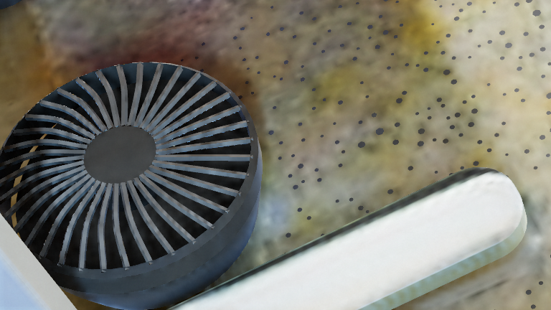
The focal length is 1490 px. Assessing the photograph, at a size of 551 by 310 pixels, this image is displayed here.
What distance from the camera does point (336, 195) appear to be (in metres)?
1.153

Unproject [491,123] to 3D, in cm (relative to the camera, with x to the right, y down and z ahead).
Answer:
(16.6, -2.4, 115.0)

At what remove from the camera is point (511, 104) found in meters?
1.155

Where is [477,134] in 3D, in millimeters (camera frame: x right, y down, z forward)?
(156, -16, 1148)

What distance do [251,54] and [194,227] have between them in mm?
214

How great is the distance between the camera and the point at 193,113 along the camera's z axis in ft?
3.730

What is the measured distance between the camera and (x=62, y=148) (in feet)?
3.900

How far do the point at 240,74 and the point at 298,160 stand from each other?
0.111 metres

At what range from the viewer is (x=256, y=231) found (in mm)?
1156

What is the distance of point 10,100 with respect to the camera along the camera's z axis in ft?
4.309

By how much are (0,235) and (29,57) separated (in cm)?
44.6

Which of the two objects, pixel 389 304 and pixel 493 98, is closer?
pixel 389 304

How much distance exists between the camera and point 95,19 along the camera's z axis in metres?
1.342

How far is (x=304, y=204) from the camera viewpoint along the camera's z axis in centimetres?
115.8

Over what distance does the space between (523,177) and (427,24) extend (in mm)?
178

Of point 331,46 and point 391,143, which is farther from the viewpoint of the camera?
point 331,46

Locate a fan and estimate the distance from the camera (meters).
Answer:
(135, 225), 1.122 meters

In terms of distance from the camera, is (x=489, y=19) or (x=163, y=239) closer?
(x=163, y=239)
